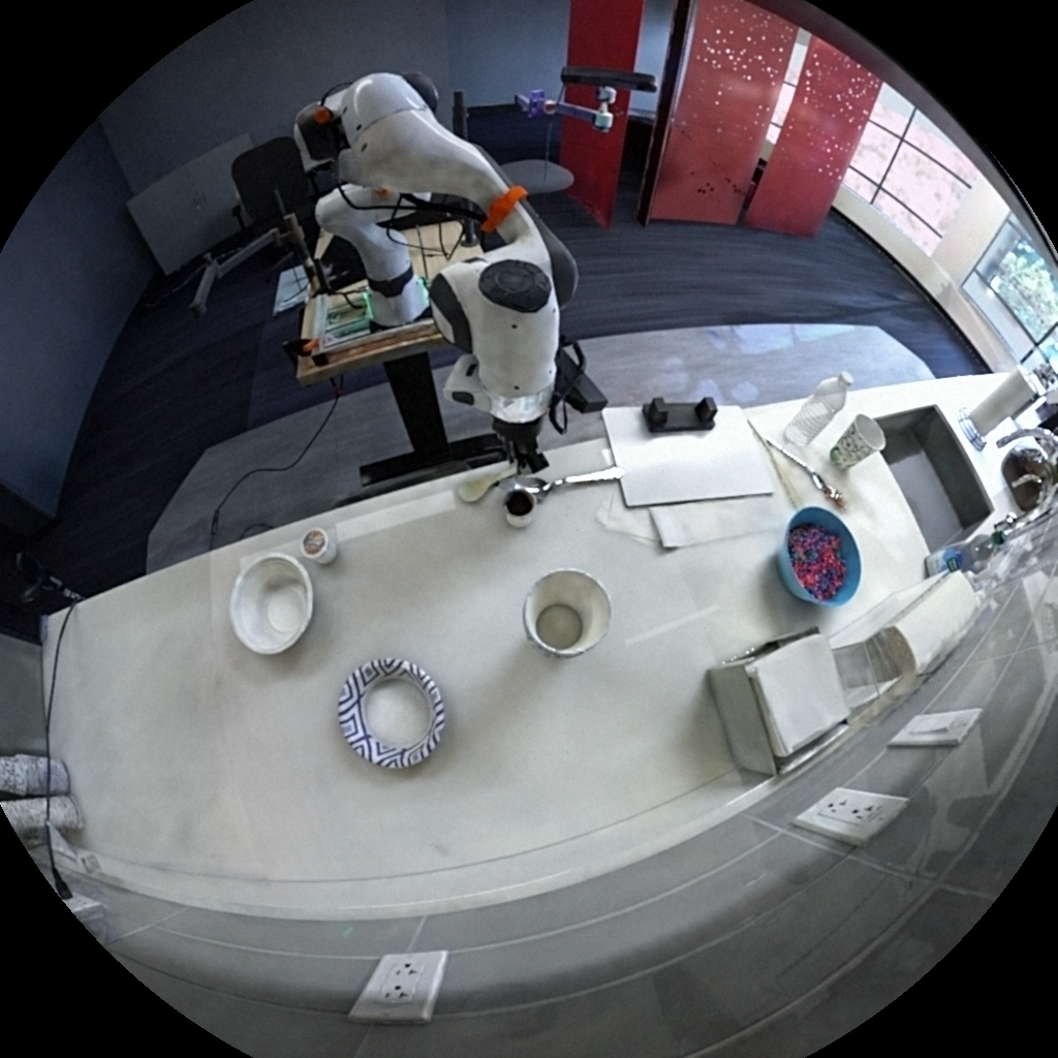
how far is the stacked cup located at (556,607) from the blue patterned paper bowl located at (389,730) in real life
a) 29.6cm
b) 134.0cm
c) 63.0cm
a
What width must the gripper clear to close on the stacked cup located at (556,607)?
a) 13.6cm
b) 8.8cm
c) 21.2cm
b
